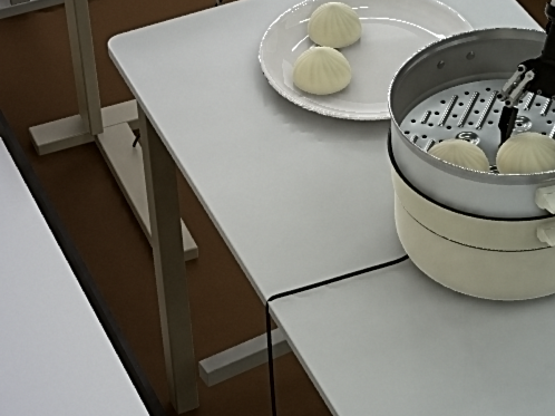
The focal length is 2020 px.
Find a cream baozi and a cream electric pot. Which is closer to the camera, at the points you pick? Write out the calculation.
Cream baozi: pixel (325, 79), depth ~ 283.1 cm
Cream electric pot: pixel (538, 263), depth ~ 247.6 cm
Depths: 247.6 < 283.1
Answer: cream electric pot
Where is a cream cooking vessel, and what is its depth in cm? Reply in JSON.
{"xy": [506, 230], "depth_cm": 243.1}
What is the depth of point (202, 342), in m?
3.54
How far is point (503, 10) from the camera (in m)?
3.01
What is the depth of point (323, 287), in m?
2.55
